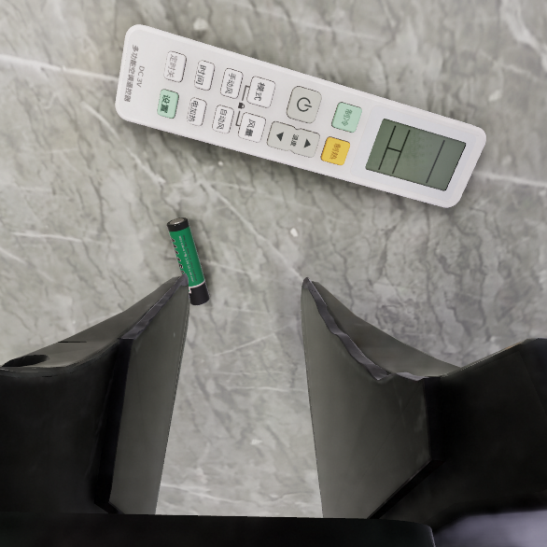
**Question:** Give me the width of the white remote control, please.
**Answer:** Maybe 35 millimetres.

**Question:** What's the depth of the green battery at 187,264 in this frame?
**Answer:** Maybe 212 millimetres.

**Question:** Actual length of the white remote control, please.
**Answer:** That's around 148 millimetres.

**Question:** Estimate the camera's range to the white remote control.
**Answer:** About 175 millimetres from the camera.

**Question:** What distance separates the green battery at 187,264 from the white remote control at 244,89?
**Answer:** Estimated: 84 millimetres.

